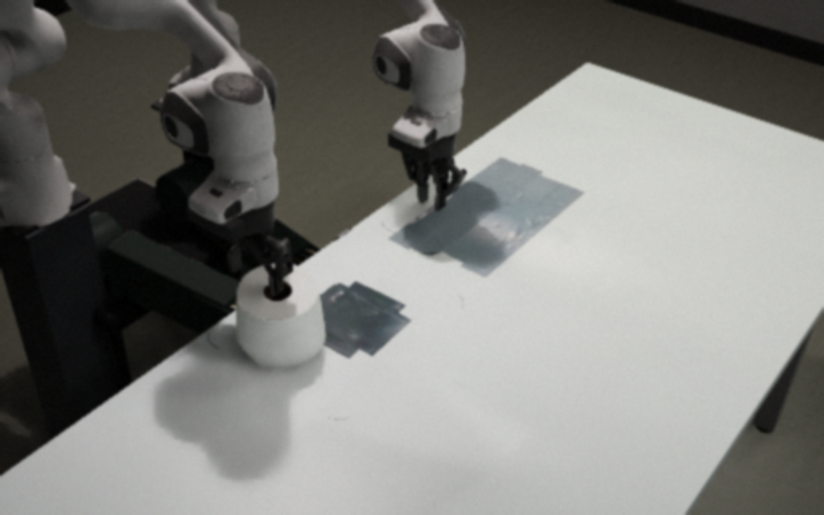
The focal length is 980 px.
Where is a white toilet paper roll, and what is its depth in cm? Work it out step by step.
Position in the image: (301, 335)
Opposite edges: (236, 317), (323, 317)
Apparent size = 323 - 236 = 87 px
Physical size ≈ 13.1 cm
Distance from the camera = focal length · physical size / apparent size = 980 · 13.1 / 87 = 147.6 cm
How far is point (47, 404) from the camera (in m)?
2.237
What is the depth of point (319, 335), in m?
1.517
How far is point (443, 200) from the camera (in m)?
1.811
